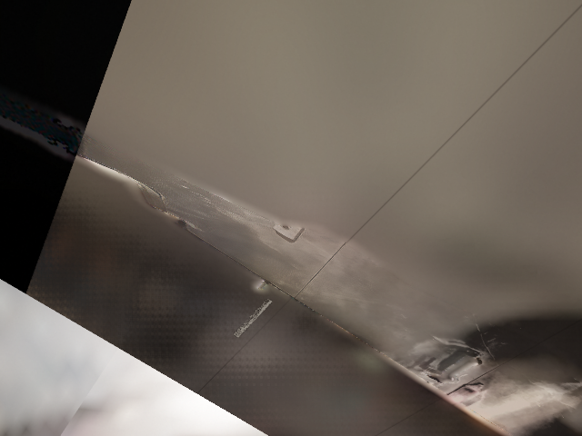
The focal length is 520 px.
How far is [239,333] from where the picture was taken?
2191mm

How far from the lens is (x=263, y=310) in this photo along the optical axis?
2065 millimetres
